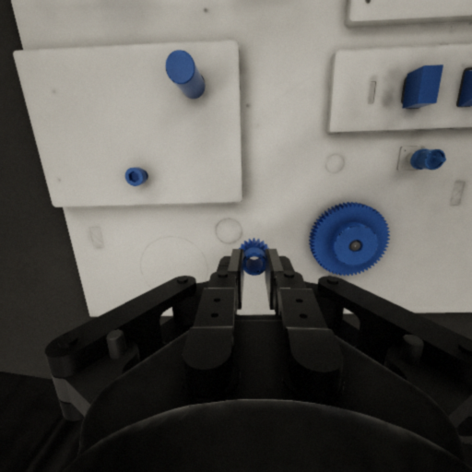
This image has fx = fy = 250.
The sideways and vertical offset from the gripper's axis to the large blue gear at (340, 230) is 6.7 centimetres to the right and 1.2 centimetres up.
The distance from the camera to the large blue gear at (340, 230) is 19.4 centimetres.
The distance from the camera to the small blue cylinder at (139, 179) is 17.5 centimetres.
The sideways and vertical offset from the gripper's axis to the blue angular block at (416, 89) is 10.2 centimetres to the right and 10.7 centimetres up.
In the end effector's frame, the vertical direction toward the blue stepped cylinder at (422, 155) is up.
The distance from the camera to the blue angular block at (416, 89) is 16.0 centimetres.
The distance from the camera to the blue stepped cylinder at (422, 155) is 17.0 centimetres.
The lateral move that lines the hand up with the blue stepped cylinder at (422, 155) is 11.4 centimetres to the right.
